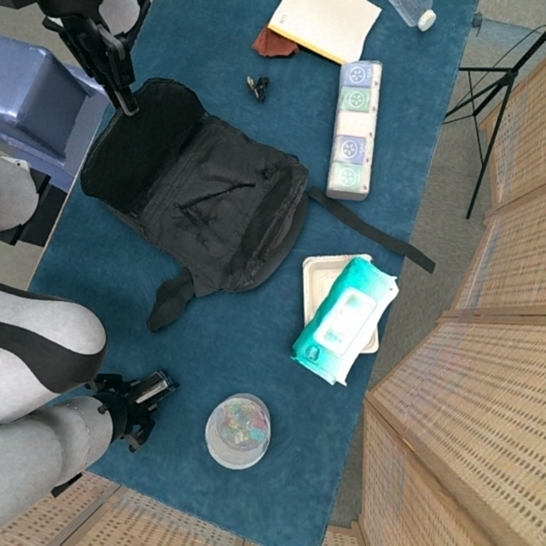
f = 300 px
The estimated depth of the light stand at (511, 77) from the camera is 108.6 cm.
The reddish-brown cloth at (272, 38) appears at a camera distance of 66.4 cm.
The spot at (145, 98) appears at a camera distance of 49.3 cm.
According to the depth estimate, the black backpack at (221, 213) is 58.3 cm from the camera.
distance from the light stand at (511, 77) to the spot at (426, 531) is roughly 143.8 cm
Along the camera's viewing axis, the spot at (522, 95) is 113.8 cm out.
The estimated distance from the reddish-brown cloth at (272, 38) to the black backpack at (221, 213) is 42.2 cm.
